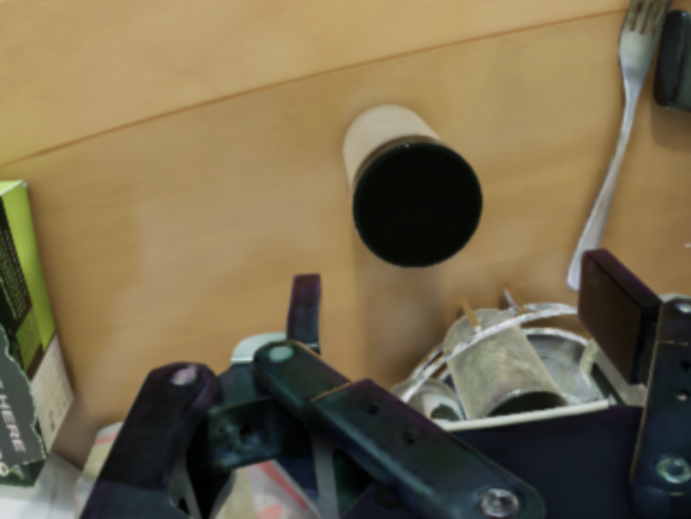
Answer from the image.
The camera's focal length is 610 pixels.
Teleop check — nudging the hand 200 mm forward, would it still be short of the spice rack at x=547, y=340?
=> No.
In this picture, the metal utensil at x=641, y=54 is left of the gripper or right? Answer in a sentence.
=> Relative to my fingers, the metal utensil at x=641, y=54 is on my right.
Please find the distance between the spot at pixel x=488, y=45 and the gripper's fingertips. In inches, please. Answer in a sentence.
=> The gap from the gripper tips to the spot at pixel x=488, y=45 is around 6.0 in.
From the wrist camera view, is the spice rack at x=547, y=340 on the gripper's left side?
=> No.
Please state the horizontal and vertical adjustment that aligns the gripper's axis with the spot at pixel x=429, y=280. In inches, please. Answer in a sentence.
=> The alignment correction needed for the spot at pixel x=429, y=280 in the gripper's own frame is 0.7 in right and 2.3 in down.
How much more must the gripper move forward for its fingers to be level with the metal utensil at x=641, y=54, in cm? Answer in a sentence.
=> The remaining forward travel before the fingers are even with the metal utensil at x=641, y=54 is 13.2 cm.
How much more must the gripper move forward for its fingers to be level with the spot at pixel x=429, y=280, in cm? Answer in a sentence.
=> Measured along the approach axis, the fingertips are short of the spot at pixel x=429, y=280 by 13.2 cm.
